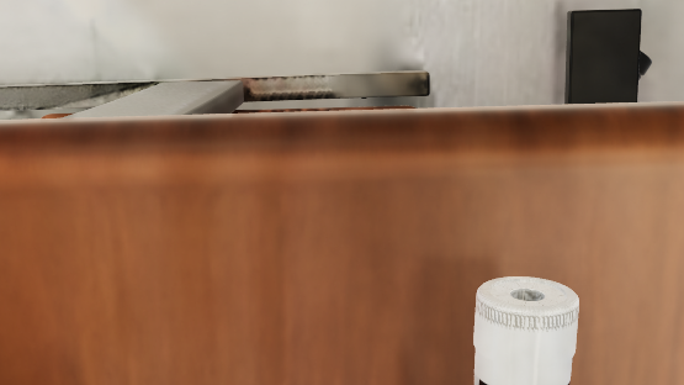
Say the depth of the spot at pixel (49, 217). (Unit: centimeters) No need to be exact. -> I'd say 19cm.
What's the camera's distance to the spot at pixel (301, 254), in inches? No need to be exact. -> The depth is 8in.
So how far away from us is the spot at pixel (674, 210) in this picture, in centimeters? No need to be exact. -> Maybe 19cm.
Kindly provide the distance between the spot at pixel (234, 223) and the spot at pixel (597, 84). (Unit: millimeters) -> I get 772mm.
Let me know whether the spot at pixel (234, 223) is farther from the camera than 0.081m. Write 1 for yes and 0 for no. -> 1
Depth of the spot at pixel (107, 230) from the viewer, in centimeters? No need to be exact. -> Its depth is about 19cm.
